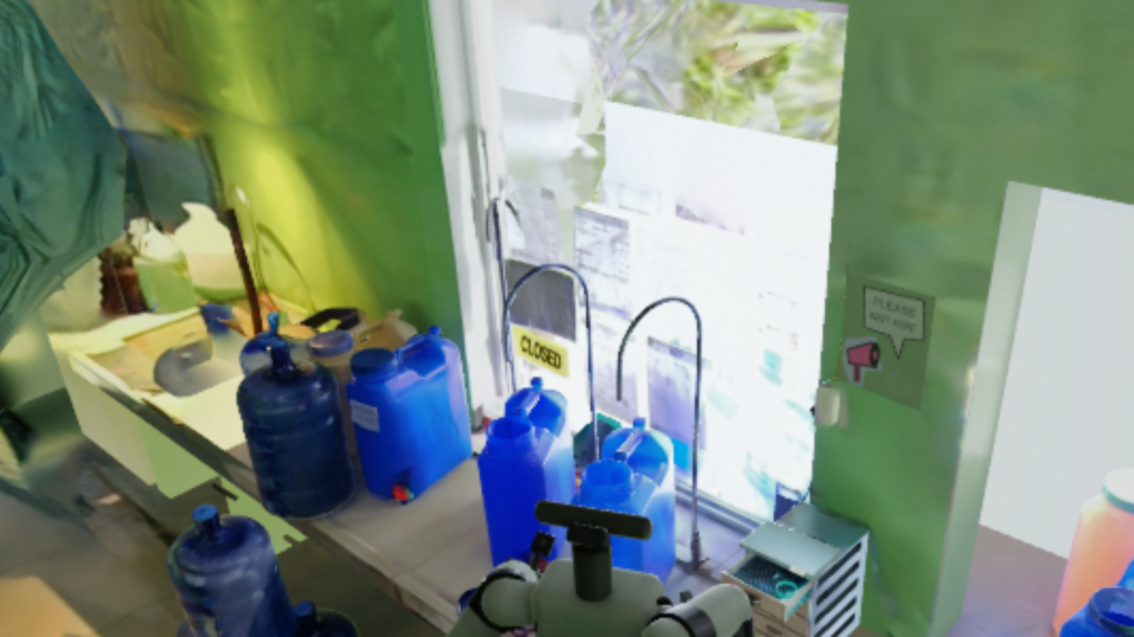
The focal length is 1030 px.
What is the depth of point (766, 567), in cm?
219.8
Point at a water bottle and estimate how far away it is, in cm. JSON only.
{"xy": [250, 625], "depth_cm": 264.3}
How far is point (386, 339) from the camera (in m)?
3.044
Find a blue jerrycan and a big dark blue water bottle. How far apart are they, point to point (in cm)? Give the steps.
Blue jerrycan: at (427, 405), depth ~ 283.8 cm
Big dark blue water bottle: at (276, 433), depth ~ 268.0 cm
Offset in the image plane ~ 37.6 cm
Depth offset = 283.8 - 268.0 = 15.8 cm
Straight-line distance = sqrt(offset in the image plane**2 + depth offset**2) = sqrt(37.6**2 + 15.8**2) = 40.8 cm
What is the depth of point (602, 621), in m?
1.569
